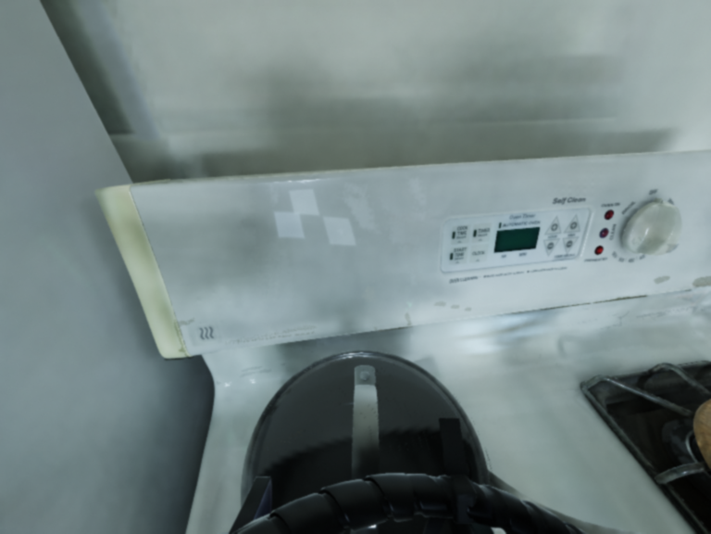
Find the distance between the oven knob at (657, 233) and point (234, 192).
14.7 inches
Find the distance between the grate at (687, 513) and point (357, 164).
20.6 inches
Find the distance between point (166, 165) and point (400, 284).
14.0 inches
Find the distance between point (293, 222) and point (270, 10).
10.2 inches
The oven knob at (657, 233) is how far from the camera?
10.1 inches
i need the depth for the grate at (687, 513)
10.4 inches
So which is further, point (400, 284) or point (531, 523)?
point (400, 284)
